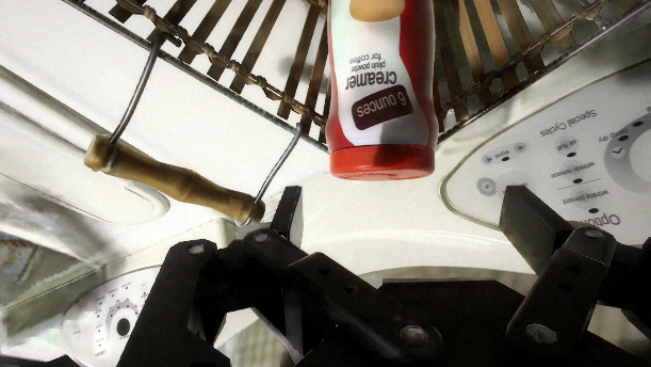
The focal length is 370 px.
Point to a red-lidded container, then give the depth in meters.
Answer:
[394,91], 0.202 meters

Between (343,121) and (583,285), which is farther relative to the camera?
(343,121)

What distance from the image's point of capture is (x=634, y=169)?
275mm

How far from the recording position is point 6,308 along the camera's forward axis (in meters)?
0.788

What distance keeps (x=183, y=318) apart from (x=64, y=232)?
1.875ft

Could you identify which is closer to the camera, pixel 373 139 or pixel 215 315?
pixel 215 315

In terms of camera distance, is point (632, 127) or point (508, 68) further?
point (632, 127)

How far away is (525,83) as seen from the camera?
0.685 ft

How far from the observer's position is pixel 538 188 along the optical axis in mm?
310

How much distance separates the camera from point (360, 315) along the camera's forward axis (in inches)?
3.06

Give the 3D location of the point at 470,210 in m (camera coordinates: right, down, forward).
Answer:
(0.134, 0.025, 0.338)

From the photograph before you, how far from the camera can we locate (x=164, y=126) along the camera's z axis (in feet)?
1.253

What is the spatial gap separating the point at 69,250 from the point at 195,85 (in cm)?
41.5

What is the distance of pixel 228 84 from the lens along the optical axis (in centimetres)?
33.8

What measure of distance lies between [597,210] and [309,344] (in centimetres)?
28.7

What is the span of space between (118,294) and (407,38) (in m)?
0.599

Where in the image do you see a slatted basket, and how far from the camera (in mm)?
[228, 203], 244 mm

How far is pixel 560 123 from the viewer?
1.002 feet

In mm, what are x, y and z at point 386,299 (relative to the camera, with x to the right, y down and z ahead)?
(14, 25, 82)
